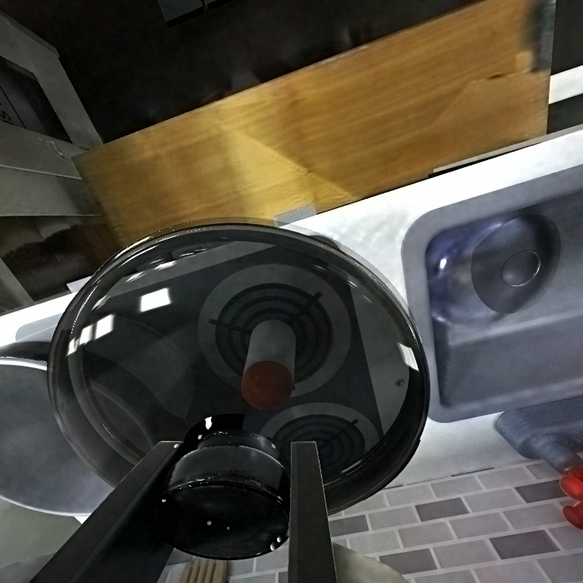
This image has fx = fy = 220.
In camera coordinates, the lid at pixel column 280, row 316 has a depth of 1.9 in.
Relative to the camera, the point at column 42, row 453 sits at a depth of 6.4 in.
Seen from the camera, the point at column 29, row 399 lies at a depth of 6.5 in.
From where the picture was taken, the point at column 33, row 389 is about 6.6 in away.
